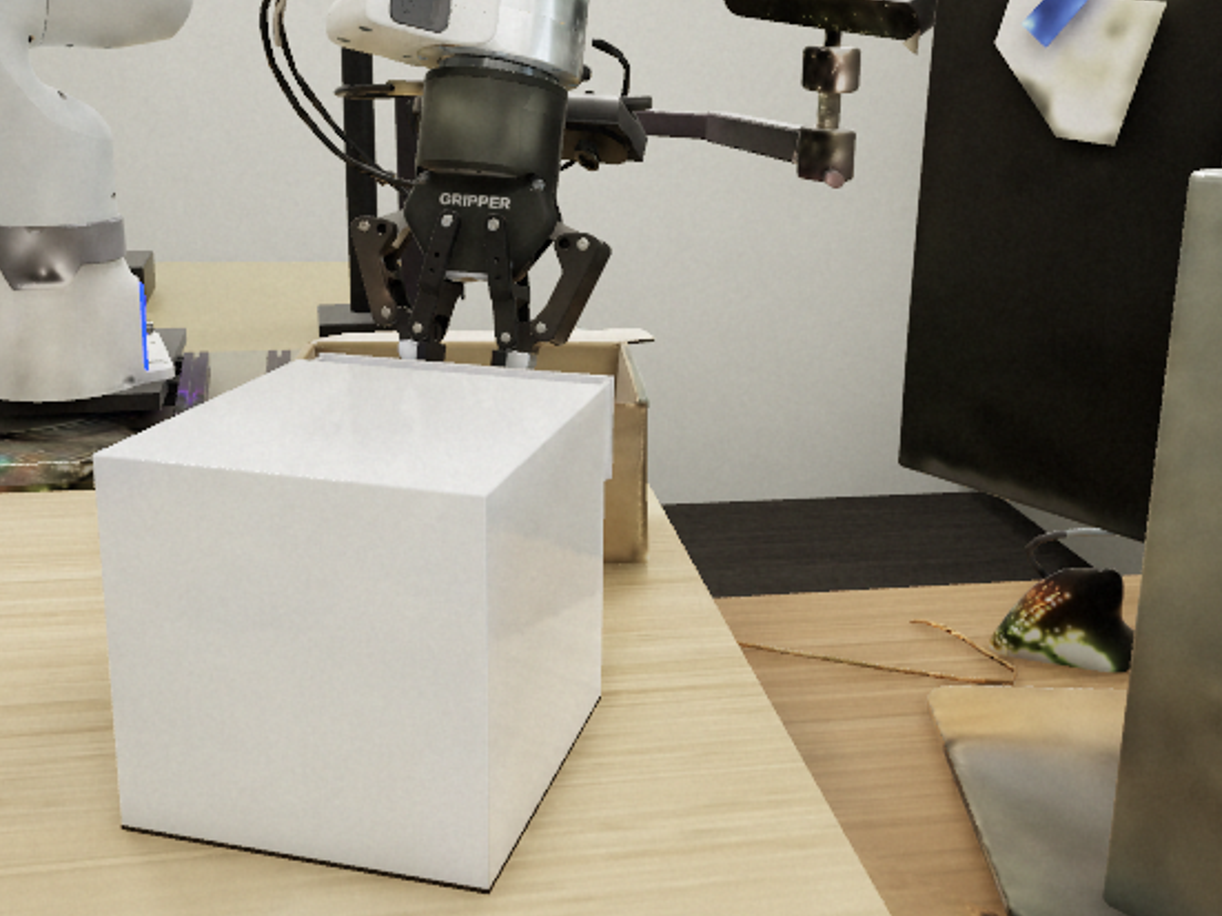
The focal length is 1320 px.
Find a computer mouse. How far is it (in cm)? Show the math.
Location: (1081, 597)
Opposite edges: (1058, 665), (1070, 568)
Size in the image = √((1070 − 1058)² + (665 − 568)²) = 98 px
Actual size ≈ 6.7 cm
Depth = focal length × actual size / size in the image = 1320 × 6.7 / 98 = 90.2 cm
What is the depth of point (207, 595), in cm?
51.1
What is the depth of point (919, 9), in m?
0.885
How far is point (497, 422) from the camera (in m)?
0.563
